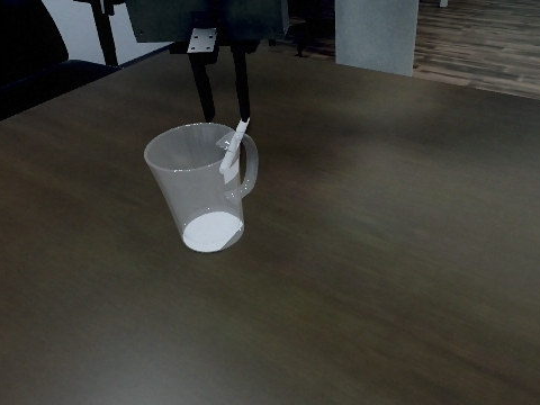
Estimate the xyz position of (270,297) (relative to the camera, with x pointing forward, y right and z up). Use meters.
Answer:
(0.388, 0.001, -0.082)

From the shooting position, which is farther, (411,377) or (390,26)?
(390,26)

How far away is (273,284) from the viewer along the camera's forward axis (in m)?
0.400

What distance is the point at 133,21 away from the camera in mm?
494

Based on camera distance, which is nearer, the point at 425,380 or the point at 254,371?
the point at 425,380

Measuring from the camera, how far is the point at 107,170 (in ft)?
1.916

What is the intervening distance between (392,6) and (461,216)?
1.631 feet

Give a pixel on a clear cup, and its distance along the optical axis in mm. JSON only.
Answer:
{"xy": [203, 163], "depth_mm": 455}

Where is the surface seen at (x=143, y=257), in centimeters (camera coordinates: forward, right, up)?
(44.8, -12.2, -5.3)

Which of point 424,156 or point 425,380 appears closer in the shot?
point 425,380

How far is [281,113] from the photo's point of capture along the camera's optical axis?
0.665 meters

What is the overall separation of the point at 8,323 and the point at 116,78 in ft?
1.804

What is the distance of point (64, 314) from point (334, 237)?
25.0 cm

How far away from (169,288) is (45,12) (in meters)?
1.809

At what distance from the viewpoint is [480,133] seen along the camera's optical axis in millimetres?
565

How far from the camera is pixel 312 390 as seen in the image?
31.6cm

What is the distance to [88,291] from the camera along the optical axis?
0.419 m

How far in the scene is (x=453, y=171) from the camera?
0.505m
